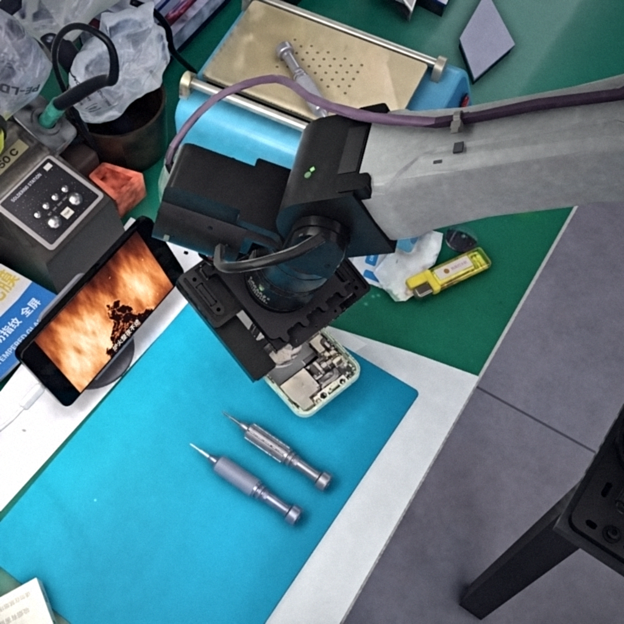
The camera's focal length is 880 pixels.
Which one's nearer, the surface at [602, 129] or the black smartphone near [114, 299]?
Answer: surface at [602, 129]
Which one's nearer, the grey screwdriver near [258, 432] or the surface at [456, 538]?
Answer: grey screwdriver near [258, 432]
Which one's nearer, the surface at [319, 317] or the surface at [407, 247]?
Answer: surface at [319, 317]
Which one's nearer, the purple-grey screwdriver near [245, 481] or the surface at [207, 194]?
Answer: surface at [207, 194]
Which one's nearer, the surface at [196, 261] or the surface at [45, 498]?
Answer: surface at [45, 498]
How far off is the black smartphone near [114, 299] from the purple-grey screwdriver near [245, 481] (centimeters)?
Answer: 19.1
